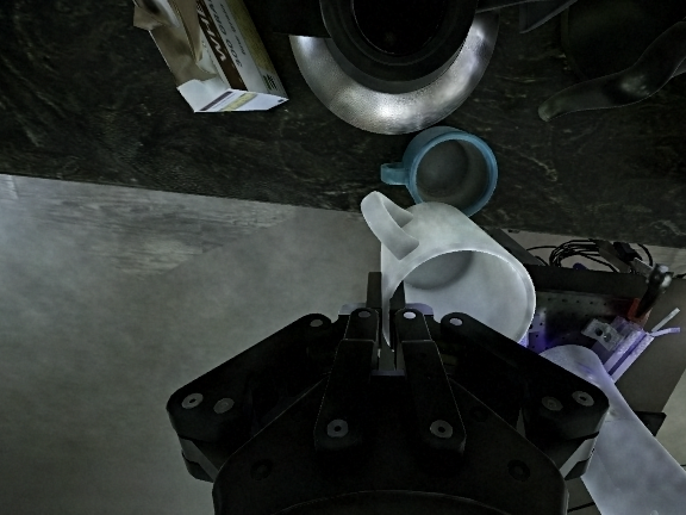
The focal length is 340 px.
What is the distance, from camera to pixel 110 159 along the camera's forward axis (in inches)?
16.60

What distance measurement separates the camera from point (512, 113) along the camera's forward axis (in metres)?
0.36

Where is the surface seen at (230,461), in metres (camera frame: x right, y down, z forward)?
(-0.026, 0.049, 0.087)

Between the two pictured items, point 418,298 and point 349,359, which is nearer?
point 349,359

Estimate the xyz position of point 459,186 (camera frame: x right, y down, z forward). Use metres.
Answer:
(0.135, -0.081, 0.380)

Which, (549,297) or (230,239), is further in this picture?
(230,239)

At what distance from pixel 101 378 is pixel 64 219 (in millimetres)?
765

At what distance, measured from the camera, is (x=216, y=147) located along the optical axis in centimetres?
40.5

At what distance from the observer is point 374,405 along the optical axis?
0.321ft

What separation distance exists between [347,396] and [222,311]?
1.54 meters

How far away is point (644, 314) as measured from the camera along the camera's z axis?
0.53 m

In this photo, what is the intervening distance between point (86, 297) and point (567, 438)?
1842 mm

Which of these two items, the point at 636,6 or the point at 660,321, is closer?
the point at 636,6

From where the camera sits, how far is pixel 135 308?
61.42 inches

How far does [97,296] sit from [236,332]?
0.57 m

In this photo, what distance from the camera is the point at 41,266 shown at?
151.4cm

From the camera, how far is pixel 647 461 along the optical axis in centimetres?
36.3
